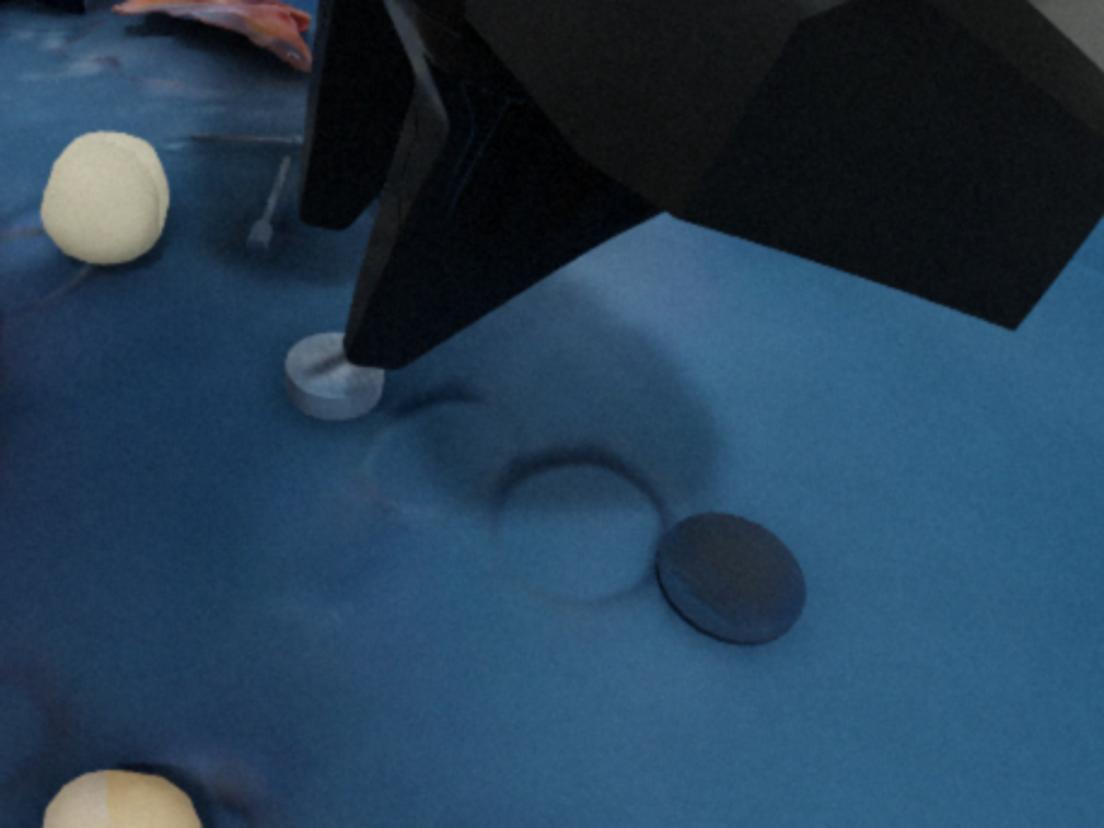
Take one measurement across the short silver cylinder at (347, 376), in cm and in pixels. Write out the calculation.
True size ≈ 2.0 cm
Edge pixels: (285, 376), (384, 376)
Apparent size = 384 − 285 = 99 px
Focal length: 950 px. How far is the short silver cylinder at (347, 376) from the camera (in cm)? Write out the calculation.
Depth = focal length × true size ÷ apparent size = 950 × 2.0 ÷ 99 = 19.2 cm
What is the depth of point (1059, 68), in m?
0.065
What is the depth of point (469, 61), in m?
0.091
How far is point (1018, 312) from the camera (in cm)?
8.4
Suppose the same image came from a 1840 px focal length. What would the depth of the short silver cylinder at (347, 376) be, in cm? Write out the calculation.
Depth = focal length × true size ÷ apparent size = 1840 × 2.0 ÷ 99 = 37.2 cm
